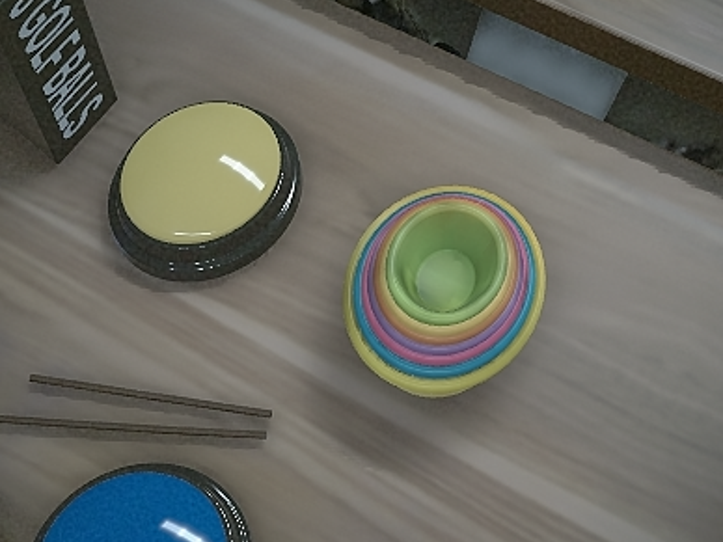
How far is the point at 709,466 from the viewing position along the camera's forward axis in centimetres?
52.4

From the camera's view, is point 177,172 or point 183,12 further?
point 183,12

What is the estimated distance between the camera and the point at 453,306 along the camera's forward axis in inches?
20.17

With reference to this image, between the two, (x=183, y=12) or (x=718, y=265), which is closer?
(x=718, y=265)

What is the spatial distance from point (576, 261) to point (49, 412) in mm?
254

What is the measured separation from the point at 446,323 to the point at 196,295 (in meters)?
0.138

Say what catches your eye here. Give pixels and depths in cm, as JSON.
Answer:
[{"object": "pink stacking cup", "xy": [440, 362], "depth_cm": 49.5}, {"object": "orange stacking cup", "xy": [377, 287], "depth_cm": 50.1}, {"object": "yellow button", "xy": [237, 205], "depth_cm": 55.5}, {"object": "green stacking cup", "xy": [423, 280], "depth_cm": 51.8}, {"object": "small stacking cup", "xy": [507, 284], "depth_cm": 49.8}]

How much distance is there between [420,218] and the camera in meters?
0.509

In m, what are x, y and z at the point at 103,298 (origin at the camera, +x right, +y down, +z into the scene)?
(-0.120, 0.013, 0.567)

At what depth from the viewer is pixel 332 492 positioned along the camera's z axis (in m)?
0.523

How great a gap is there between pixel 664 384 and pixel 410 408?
118 millimetres

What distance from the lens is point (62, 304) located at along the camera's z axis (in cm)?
56.7

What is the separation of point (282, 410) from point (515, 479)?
0.109 meters

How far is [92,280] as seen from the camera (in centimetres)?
57.2

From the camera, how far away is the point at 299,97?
2.024 ft

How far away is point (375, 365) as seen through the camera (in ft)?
1.650

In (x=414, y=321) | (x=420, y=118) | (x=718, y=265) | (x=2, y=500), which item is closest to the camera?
(x=414, y=321)

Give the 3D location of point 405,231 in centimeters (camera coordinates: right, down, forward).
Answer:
(1.9, -1.7, 50.6)
